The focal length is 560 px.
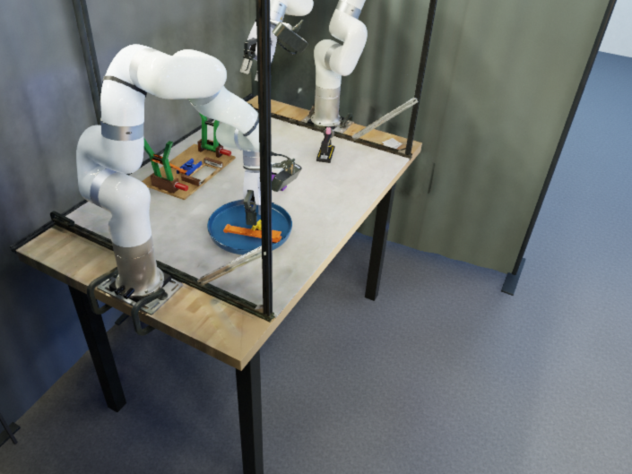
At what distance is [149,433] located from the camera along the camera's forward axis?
202.0 centimetres

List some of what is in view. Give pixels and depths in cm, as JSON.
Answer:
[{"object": "machine", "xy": [326, 152], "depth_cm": 197.5}]

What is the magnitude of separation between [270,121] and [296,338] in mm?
1483

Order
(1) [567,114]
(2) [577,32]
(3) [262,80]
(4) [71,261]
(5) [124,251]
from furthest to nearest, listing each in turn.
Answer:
1. (1) [567,114]
2. (2) [577,32]
3. (4) [71,261]
4. (5) [124,251]
5. (3) [262,80]

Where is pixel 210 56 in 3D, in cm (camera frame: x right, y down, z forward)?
(-23.1, -39.4, 121.3)

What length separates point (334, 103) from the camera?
2147 mm

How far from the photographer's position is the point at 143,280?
1412 millimetres

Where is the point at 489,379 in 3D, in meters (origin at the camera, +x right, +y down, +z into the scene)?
(0.705, 0.581, 2.272)

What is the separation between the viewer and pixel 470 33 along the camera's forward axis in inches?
85.69

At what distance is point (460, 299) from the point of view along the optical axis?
2.622 metres

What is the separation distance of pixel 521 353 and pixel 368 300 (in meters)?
0.695

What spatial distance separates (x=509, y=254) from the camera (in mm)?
2703

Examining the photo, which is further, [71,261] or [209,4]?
[209,4]

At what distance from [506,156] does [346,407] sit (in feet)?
4.146

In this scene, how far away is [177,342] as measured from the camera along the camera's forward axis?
7.704 ft

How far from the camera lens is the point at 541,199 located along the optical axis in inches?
97.03

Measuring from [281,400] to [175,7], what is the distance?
1545mm

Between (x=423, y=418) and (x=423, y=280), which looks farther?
(x=423, y=280)
